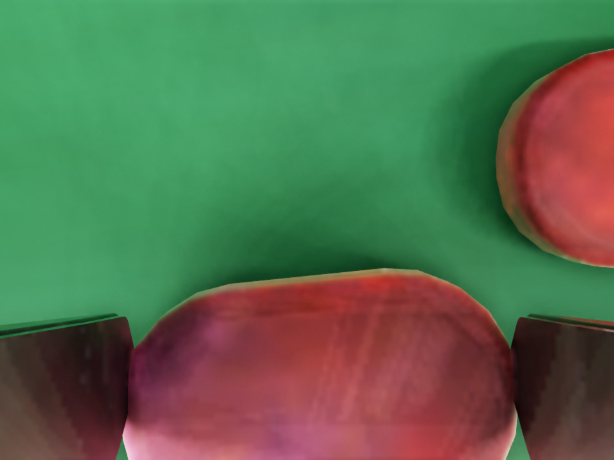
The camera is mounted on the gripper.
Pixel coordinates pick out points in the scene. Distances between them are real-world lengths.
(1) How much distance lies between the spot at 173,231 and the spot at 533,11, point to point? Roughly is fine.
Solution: Approximately 7 cm.
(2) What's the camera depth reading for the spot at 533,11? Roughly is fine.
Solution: Approximately 12 cm.
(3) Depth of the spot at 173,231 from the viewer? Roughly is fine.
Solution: Approximately 12 cm.
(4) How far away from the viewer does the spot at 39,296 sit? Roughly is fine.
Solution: Approximately 12 cm.
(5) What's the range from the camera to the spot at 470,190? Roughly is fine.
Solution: Approximately 12 cm.
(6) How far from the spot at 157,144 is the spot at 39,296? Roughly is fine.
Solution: Approximately 3 cm.
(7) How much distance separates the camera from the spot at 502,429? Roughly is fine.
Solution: Approximately 10 cm.
